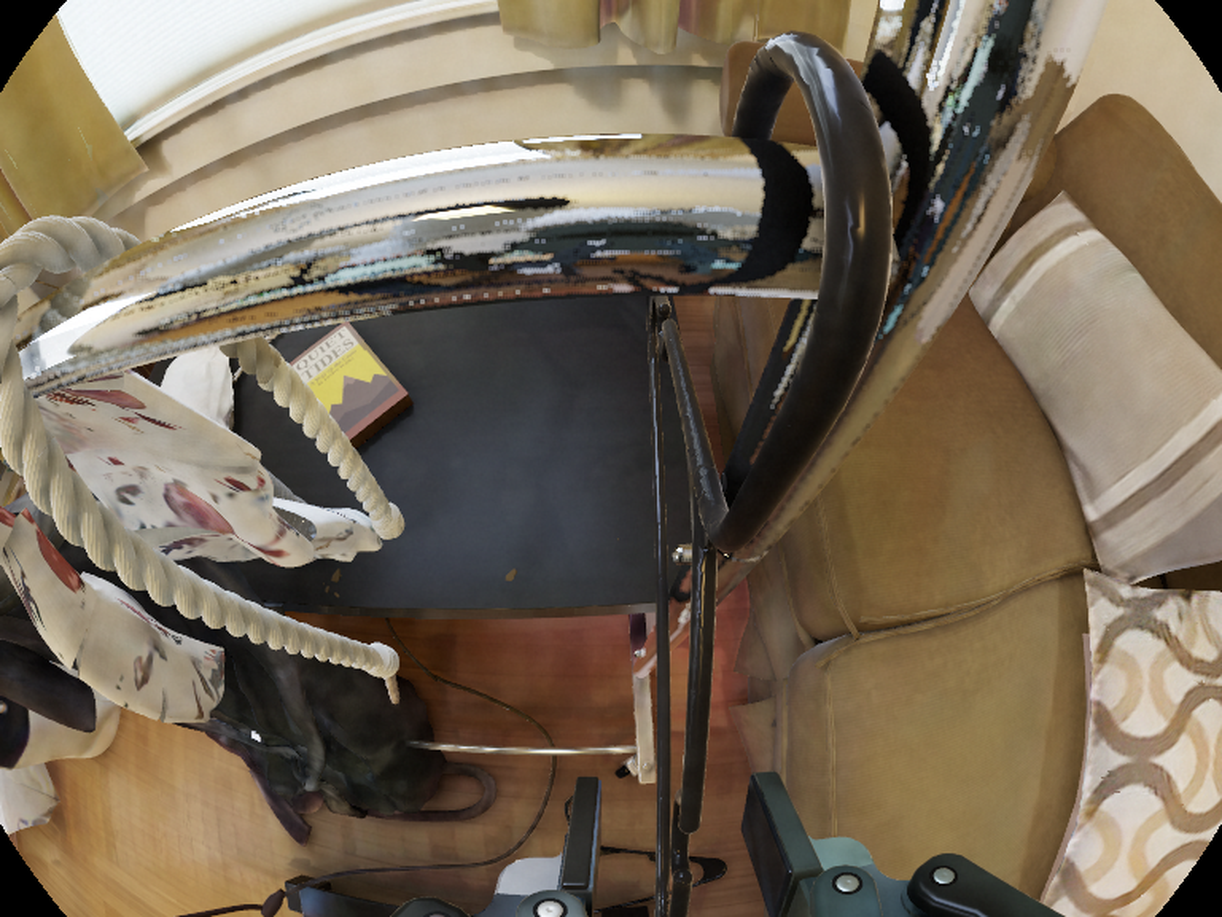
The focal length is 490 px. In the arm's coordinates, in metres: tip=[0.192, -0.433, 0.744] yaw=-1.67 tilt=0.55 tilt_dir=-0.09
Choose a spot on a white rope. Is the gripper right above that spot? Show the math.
White rope: pixel (263, 624)
Where the gripper would land: (623, 717)
Offset right in the image ≈ -0.128 m
Offset up in the image ≈ 0.040 m
Image right, in the arm's axes = (cos(yaw), sin(yaw)) = (cos(-1.67), sin(-1.67)) = (-0.099, -0.995)
Image up, in the arm's axes = (-sin(yaw), cos(yaw)) = (0.995, -0.099)
Move = offset right × image right + offset up × image up = -0.128 × (-0.099, -0.995) + 0.040 × (0.995, -0.099) = (0.052, 0.123) m
Goal = tip + move = (0.192, -0.433) + (0.052, 0.123) = (0.244, -0.310) m
Distance to move = √(0.052² + 0.123²) = 0.134 m
Lined up (within 0.02 m)? 0.134 ≥ 0.02, so no
